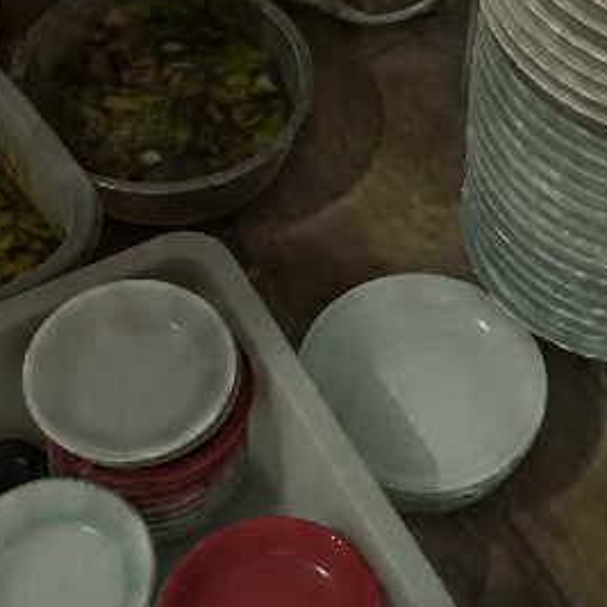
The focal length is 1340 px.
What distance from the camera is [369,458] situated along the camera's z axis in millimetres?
651

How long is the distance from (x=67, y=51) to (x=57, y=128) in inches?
2.23

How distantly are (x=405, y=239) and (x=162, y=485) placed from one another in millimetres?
227

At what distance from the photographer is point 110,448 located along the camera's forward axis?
23.80 inches

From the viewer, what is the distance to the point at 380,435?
2.171 feet

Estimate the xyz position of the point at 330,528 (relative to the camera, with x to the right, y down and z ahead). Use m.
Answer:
(0.013, 0.102, 0.614)

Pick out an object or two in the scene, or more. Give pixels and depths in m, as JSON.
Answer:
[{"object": "white sauce dish", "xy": [137, 337], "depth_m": 0.642}]

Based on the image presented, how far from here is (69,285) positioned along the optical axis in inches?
25.31

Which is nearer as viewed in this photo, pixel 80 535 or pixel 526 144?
pixel 526 144

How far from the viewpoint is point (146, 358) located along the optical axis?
0.636m

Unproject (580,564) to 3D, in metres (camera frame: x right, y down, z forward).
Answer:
(0.137, 0.129, 0.655)

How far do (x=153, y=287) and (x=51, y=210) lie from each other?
11.7cm

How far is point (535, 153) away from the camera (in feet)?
1.887

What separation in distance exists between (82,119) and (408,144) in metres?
0.189

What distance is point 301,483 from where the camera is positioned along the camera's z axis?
629 mm

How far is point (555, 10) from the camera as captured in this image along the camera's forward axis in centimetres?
51.7
